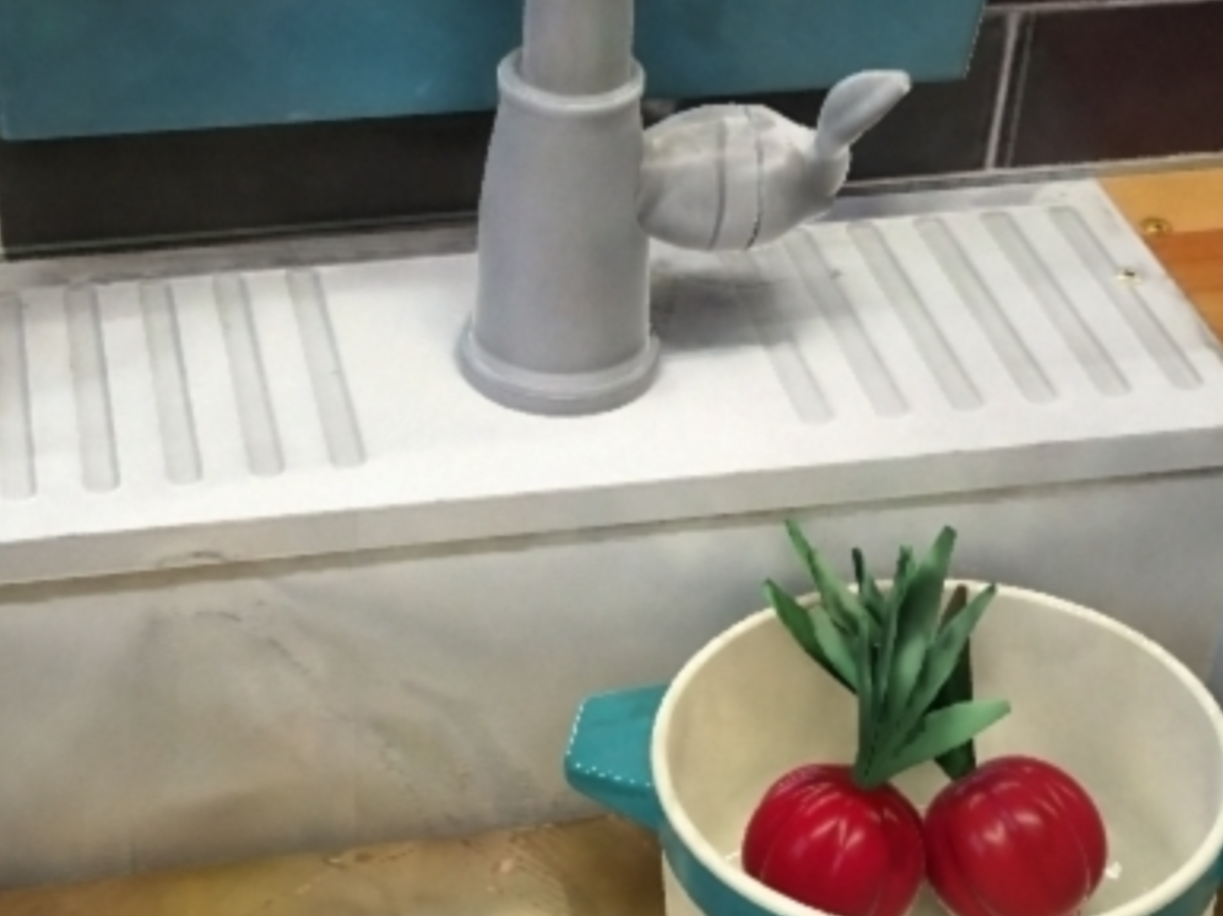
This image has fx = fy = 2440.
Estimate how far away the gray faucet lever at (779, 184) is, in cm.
55.3
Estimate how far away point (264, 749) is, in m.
0.576
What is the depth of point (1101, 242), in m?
0.631
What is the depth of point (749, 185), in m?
0.543
